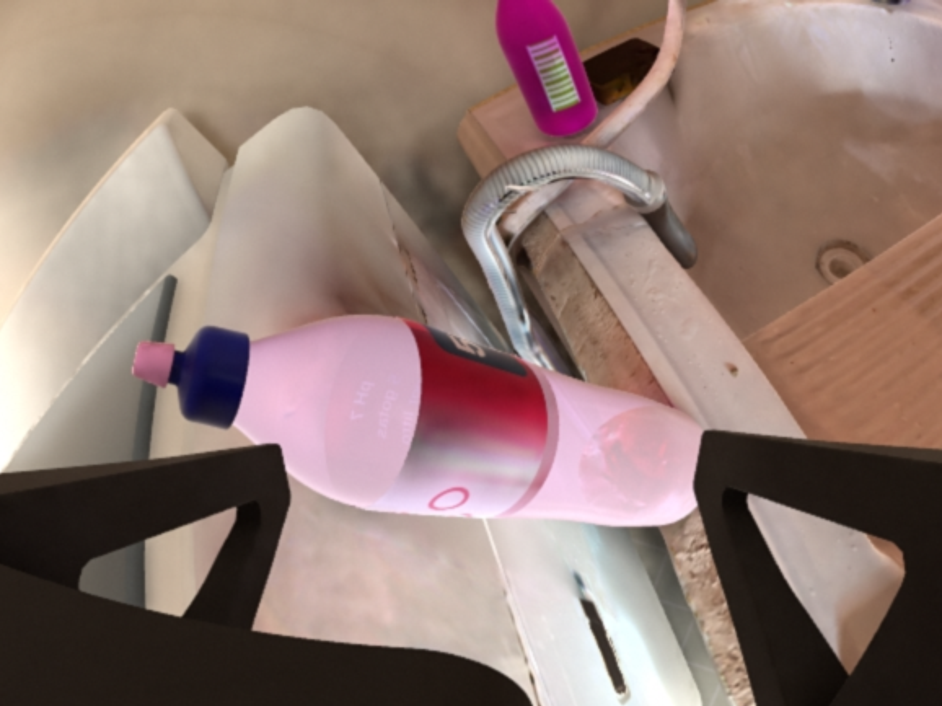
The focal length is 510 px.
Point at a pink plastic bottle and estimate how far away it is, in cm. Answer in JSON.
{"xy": [387, 432], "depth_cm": 12.7}
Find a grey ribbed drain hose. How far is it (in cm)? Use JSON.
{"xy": [642, 185], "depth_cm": 33.1}
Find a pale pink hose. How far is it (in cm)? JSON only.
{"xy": [651, 83], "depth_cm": 36.3}
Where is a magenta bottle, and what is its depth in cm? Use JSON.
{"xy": [533, 46], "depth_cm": 35.4}
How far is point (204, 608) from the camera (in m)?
0.074
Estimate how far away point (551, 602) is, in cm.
29.5
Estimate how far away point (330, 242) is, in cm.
26.7
